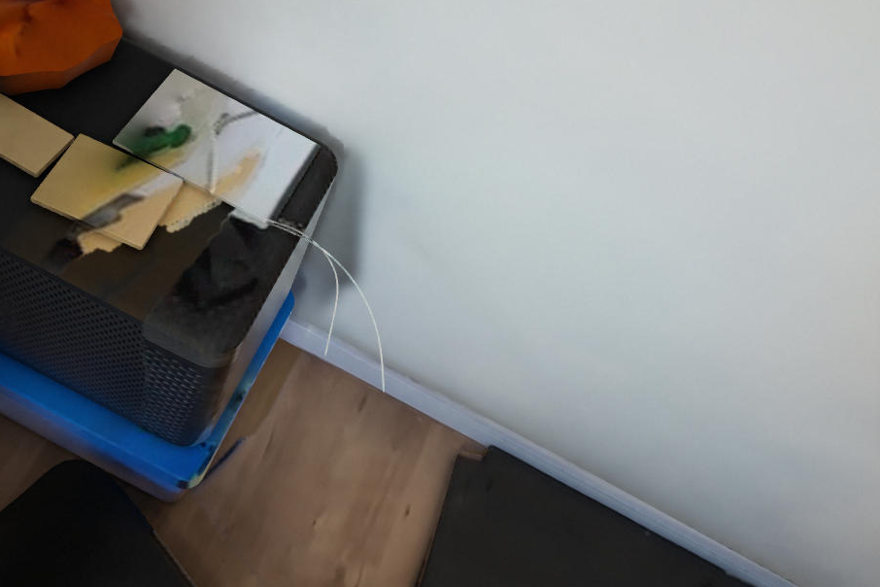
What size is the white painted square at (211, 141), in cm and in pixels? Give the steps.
Physical size ~ 18.6 cm
Edge pixels: (142, 105), (296, 186)
Size in pixels = sqrt((296 - 142)**2 + (186 - 105)**2) = 174 px
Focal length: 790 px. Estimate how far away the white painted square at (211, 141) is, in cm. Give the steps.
Distance from the camera = focal length * physical size / size in pixels = 790 * 18.6 / 174 = 84.4 cm
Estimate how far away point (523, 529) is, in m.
1.265
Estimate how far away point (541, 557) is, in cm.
125.0
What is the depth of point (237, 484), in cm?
119.4
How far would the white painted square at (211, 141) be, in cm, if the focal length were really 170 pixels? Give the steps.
Distance from the camera = focal length * physical size / size in pixels = 170 * 18.6 / 174 = 18.2 cm
